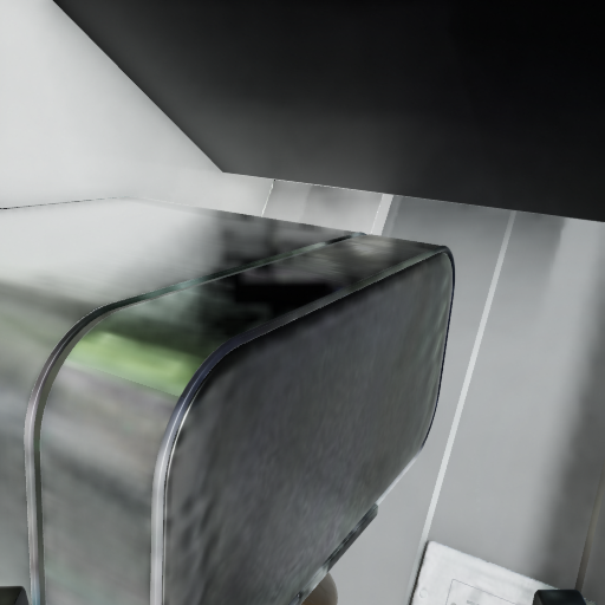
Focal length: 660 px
| line length pixel x=24, y=264 to pixel x=564, y=339 (inches) | 14.4 |
| range pixel x=481, y=404 to pixel x=391, y=32 (inches) | 11.1 |
| which farther pixel x=475, y=32 vs pixel x=481, y=404 | pixel x=481, y=404 |
| pixel x=564, y=339 z-depth (inches) | 18.2 |
| shallower of pixel x=24, y=264 and pixel x=391, y=32 | pixel x=24, y=264 |
| closer to camera (pixel x=220, y=604 vs pixel x=206, y=144) | pixel x=220, y=604 |
| pixel x=220, y=604–pixel x=475, y=32 distance (inches) | 9.2 |
